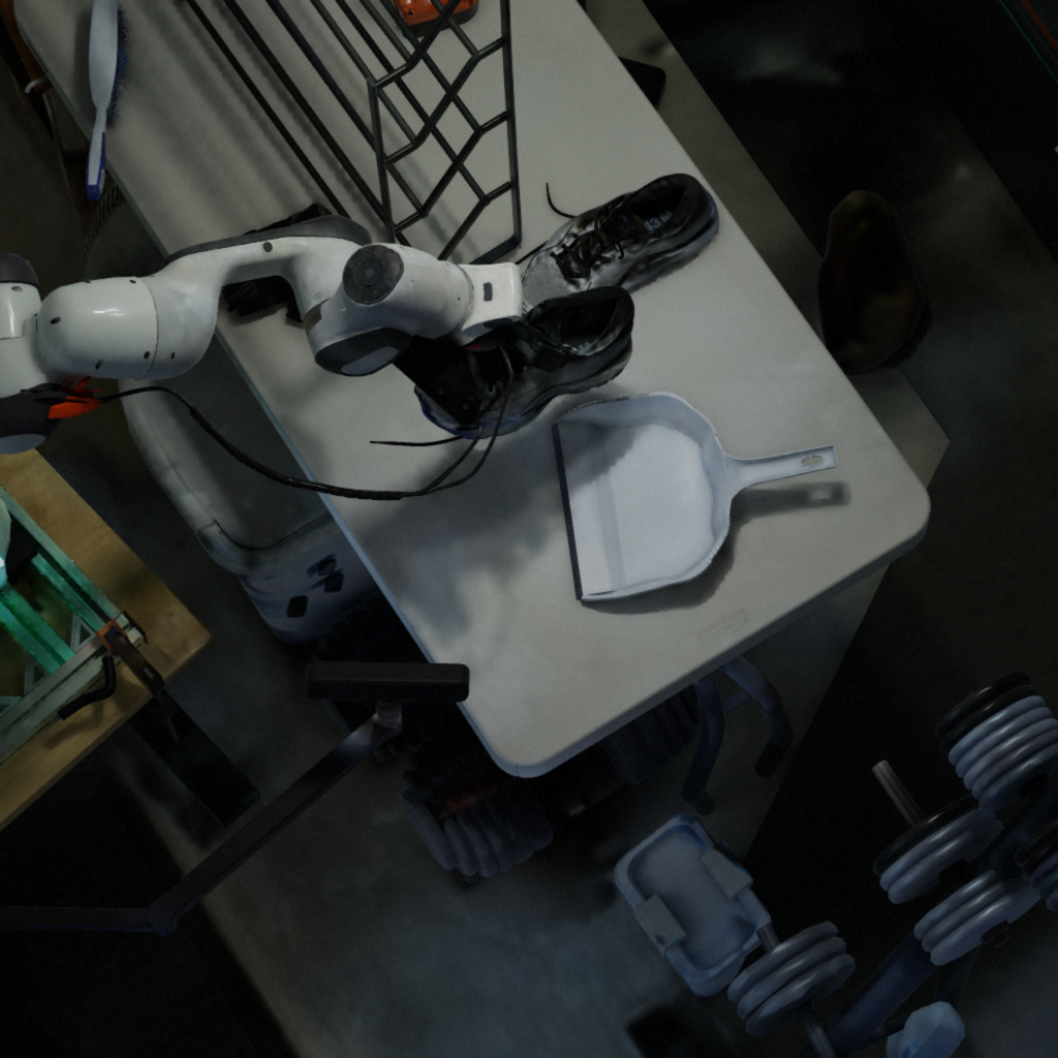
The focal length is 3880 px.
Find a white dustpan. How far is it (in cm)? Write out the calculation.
Pixel: (653, 525)
Endpoints: (563, 505), (836, 466)
Size in pixels = sqrt((836 - 563)^2 + (505 - 466)^2) = 276 px
Real size ≈ 33.2 cm
Distance = focal length * real size / size in pixels = 3880 * 33.2 / 276 = 466.7 cm
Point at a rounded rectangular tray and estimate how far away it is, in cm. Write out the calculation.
Pixel: (675, 910)
Endpoints: (647, 837), (742, 963)
Size in pixels = sqrt((742 - 647)^2 + (963 - 837)^2) = 158 px
Real size ≈ 20.9 cm
Distance = focal length * real size / size in pixels = 3880 * 20.9 / 158 = 513.2 cm
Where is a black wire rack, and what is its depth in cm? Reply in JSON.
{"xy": [483, 203], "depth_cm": 462.3}
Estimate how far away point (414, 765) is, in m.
5.288
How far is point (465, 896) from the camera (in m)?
5.408
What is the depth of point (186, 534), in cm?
558.8
